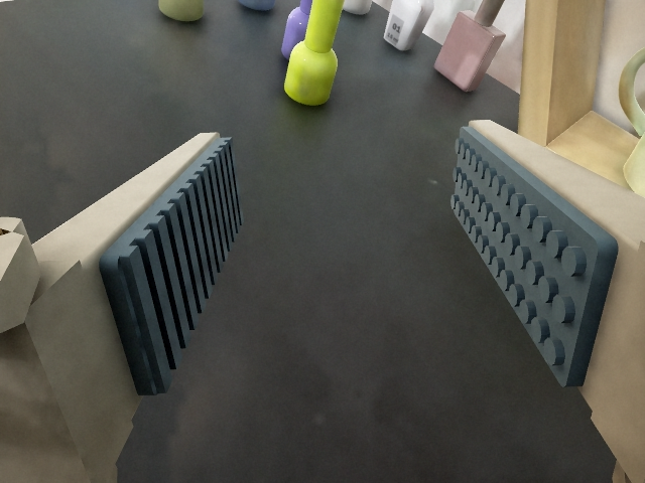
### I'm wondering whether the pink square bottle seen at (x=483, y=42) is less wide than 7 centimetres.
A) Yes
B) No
A

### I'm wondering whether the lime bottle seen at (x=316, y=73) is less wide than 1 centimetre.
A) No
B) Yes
A

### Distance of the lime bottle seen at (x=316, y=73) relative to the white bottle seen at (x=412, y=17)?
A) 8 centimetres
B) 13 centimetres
B

